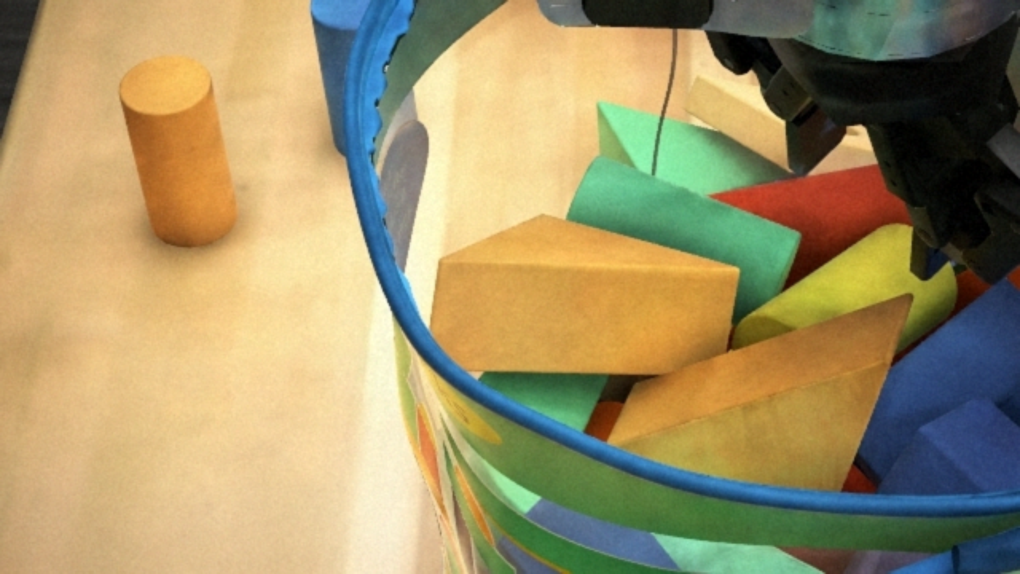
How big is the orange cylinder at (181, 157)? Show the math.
Real size ≈ 8.3 cm
Opposite edges: (158, 57), (202, 245)
Apparent size = √((202 - 158)² + (245 - 57)²) = 193 px
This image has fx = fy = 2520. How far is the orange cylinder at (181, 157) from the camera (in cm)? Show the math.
Depth = focal length × real size / apparent size = 2520 × 8.3 / 193 = 108.4 cm
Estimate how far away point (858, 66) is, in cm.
63.4
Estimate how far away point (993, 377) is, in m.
0.811
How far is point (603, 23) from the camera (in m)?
0.614
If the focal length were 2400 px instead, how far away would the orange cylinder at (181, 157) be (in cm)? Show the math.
Depth = focal length × real size / apparent size = 2400 × 8.3 / 193 = 103.2 cm
